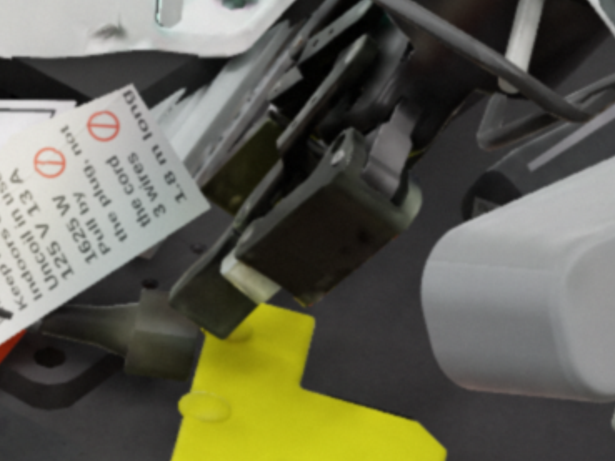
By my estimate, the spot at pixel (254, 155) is 1175mm from the camera.
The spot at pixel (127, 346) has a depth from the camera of 1194mm.
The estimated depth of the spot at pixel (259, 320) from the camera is 1194mm.
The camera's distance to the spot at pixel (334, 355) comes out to 1245mm.
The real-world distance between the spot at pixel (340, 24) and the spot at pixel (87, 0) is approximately 170mm.
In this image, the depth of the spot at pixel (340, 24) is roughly 1131mm.
